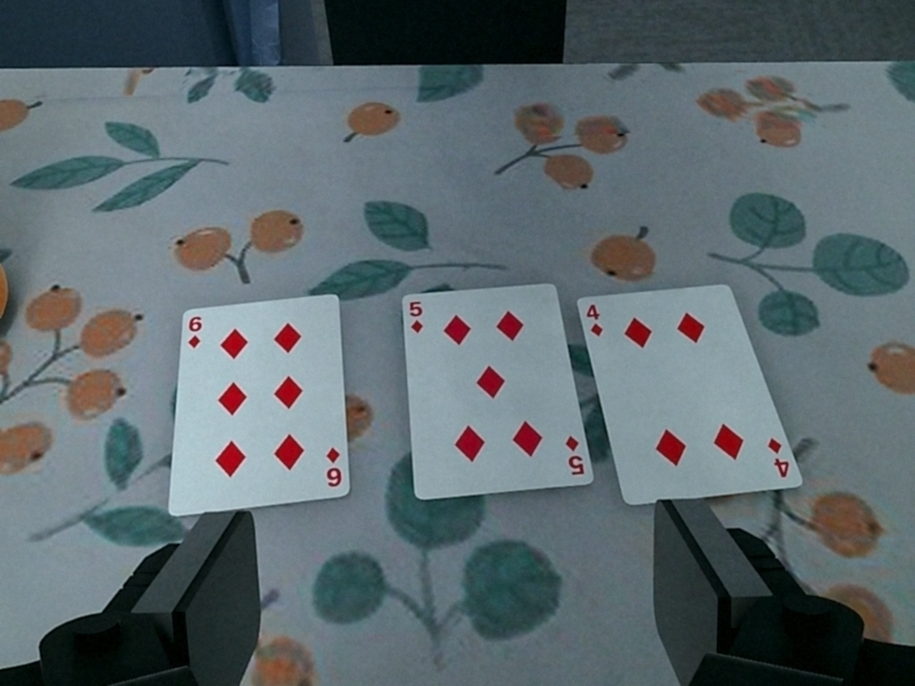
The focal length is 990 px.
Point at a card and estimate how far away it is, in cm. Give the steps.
Pixel: (258, 447)
Edges: (176, 409), (344, 400)
Span in pixels = √((344 − 176)² + (409 − 400)²) = 168 px
True span ≈ 5.7 cm
Depth = focal length × true span ÷ span in pixels = 990 × 5.7 ÷ 168 = 33.6 cm
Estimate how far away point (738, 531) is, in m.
0.147
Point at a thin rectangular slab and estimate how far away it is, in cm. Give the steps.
Pixel: (642, 351)
Edges: (603, 412), (762, 375)
Span in pixels = √((762 − 603)² + (412 − 375)²) = 163 px
True span ≈ 5.7 cm
Depth = focal length × true span ÷ span in pixels = 990 × 5.7 ÷ 163 = 34.6 cm
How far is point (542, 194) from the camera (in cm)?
40.4
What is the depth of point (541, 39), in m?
0.592
